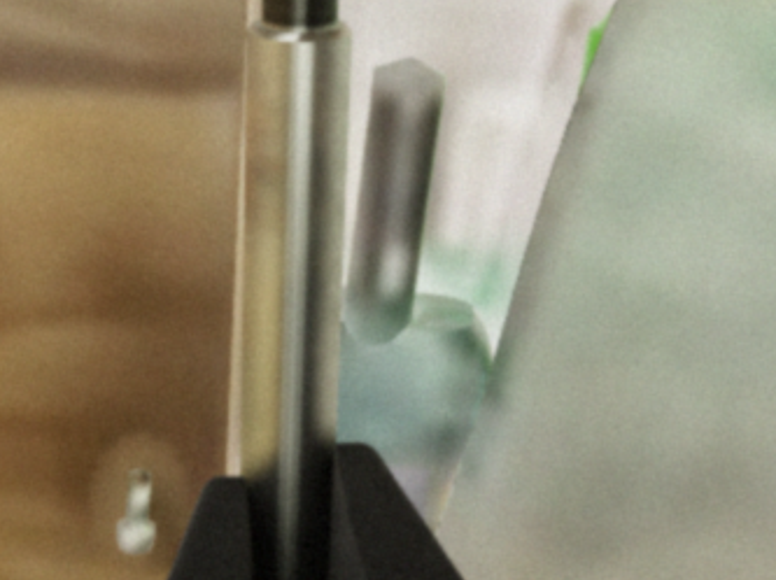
Is the gap between the fingertips and the small screw at pixel 140,527 smaller than 180 millimetres? Answer yes or no. Answer: Yes.
